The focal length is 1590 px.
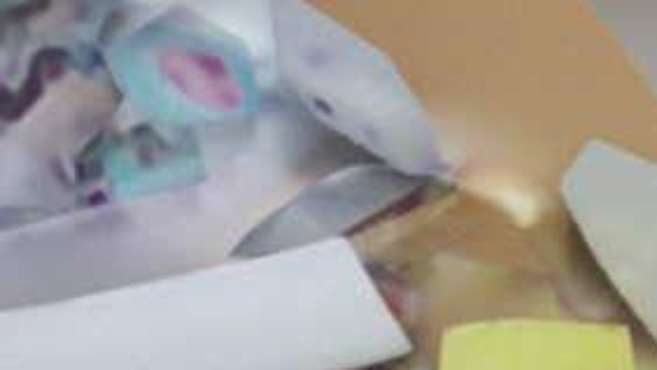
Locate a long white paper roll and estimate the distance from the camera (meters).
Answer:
[166,359], 0.571 meters

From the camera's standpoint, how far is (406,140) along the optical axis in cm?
68.0

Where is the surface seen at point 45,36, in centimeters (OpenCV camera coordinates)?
(-13.9, -7.3, 79.3)

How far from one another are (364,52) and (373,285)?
0.138m

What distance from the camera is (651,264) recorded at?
2.039ft

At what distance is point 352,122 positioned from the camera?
690 mm

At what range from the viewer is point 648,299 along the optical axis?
60.7 cm

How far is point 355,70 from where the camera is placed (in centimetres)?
71.8

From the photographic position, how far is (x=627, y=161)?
2.239 ft

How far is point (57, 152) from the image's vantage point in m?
0.736

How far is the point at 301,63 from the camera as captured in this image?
724mm

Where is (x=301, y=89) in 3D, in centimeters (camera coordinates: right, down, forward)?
(-1.2, -4.2, 71.0)
